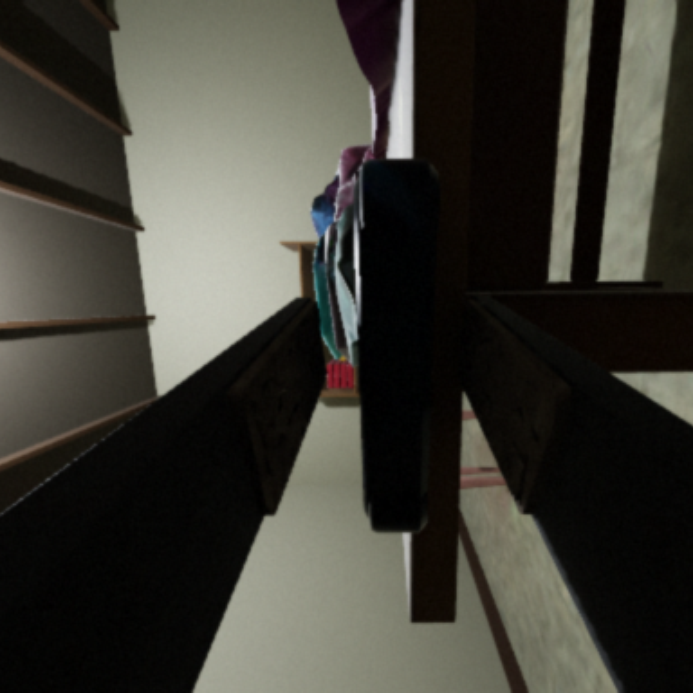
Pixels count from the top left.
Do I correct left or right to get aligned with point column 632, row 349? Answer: I'd say right.
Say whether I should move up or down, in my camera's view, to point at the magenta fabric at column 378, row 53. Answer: It's up.
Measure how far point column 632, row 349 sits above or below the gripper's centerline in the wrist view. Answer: Shift 3.8cm down to line up.
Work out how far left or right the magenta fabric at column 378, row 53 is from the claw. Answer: From here, 0.7cm left.
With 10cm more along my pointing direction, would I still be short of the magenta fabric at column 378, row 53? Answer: Yes
